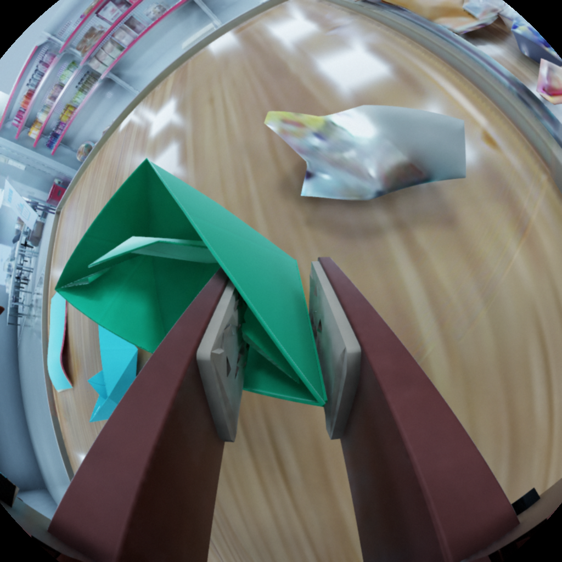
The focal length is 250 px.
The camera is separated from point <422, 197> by 16.4 centimeters.
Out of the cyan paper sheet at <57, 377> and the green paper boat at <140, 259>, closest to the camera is the green paper boat.
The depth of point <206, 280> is 12.7 centimeters.
